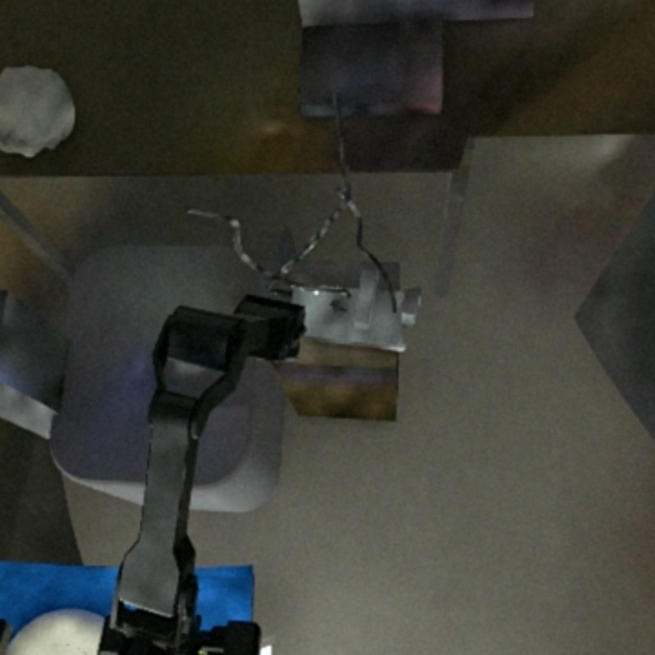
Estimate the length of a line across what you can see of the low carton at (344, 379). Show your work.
Actual span ≈ 22.5 cm
Endpoints: (276, 375), (398, 383)
Span in the image = sqrt((398 - 276)^2 + (383 - 375)^2) = 122 px
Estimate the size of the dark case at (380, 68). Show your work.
Actual span ≈ 22.4 cm
Endpoints: (300, 70), (443, 67)
Span in the image = sqrt((443 - 300)^2 + (70 - 67)^2) = 143 px
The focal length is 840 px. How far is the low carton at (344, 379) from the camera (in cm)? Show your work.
Depth = focal length * actual span / span in the image = 840 * 22.5 / 122 = 154.9 cm
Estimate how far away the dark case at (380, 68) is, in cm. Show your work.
Depth = focal length * actual span / span in the image = 840 * 22.4 / 143 = 131.6 cm
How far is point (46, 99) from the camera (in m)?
1.373
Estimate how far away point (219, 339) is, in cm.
81.3
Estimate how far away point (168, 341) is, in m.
0.839
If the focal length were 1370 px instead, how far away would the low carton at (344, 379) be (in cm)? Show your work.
Depth = focal length * actual span / span in the image = 1370 * 22.5 / 122 = 252.7 cm
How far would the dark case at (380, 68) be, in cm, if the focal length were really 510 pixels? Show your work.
Depth = focal length * actual span / span in the image = 510 * 22.4 / 143 = 79.9 cm
